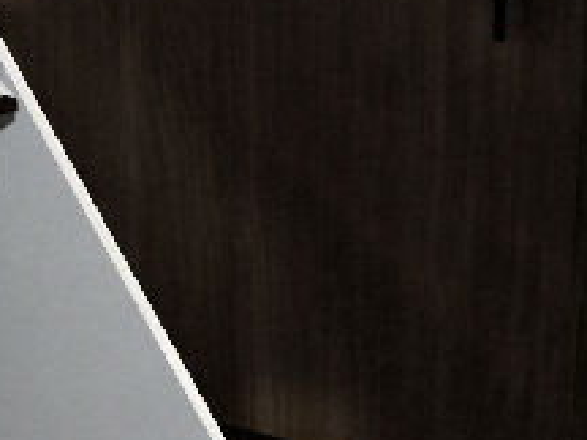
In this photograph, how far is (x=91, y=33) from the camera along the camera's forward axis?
9.522 ft

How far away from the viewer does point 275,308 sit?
9.774 ft

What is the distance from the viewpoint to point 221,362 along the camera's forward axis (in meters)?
3.031

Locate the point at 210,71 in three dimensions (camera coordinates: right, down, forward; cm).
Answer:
(-5.9, -10.6, 287.8)

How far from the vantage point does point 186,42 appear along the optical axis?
9.422 feet

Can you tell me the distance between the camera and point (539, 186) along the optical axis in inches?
110.94

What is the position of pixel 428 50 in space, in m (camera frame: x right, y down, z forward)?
(0.094, -0.118, 2.790)

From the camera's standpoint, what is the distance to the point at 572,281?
2854mm

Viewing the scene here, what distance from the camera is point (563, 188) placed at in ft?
9.221

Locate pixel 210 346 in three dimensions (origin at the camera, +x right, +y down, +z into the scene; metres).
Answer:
(-0.062, 0.095, 3.026)

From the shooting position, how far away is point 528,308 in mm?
2883

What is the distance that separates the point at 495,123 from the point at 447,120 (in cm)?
3.7

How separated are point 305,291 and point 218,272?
7.0 cm

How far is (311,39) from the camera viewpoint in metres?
2.826
